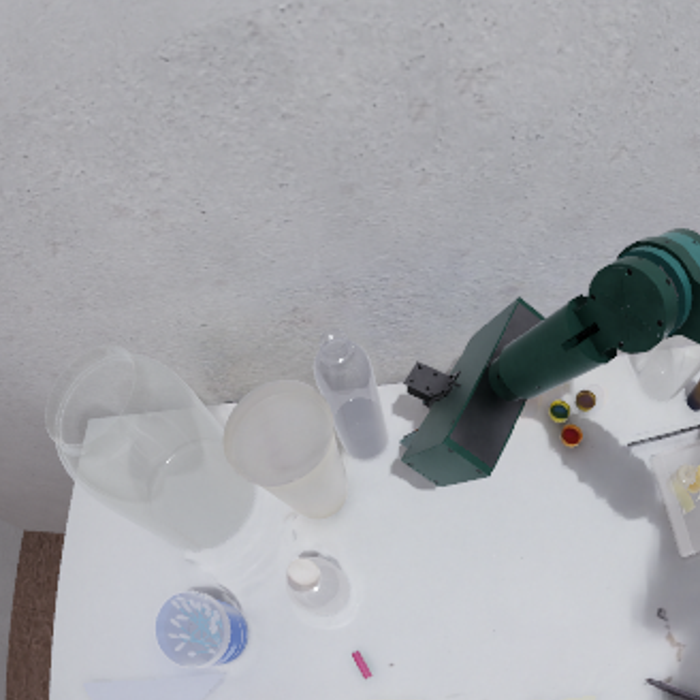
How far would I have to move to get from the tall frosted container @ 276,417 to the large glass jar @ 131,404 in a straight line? ~130 mm
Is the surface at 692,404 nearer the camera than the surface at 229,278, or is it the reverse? The surface at 229,278
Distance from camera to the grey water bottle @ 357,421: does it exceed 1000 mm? No
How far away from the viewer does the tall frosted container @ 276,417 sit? ~405 mm
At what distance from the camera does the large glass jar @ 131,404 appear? ~329 mm
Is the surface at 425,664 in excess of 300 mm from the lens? Yes
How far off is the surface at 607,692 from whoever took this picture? ~320 mm
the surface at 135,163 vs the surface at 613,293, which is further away The surface at 135,163
